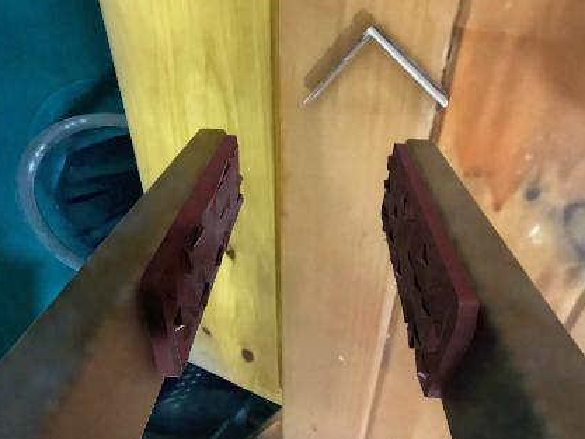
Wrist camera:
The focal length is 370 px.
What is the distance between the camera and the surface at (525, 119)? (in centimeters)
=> 21 cm
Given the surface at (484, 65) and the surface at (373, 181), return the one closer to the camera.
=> the surface at (484, 65)
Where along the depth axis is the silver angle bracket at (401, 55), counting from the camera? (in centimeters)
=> 21 cm
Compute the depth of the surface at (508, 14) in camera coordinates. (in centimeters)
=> 19 cm
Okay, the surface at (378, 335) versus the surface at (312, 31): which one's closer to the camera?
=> the surface at (312, 31)
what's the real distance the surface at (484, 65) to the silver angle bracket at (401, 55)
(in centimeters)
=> 5 cm
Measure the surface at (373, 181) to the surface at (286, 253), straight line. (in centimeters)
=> 12 cm
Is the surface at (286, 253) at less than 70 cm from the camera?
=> yes
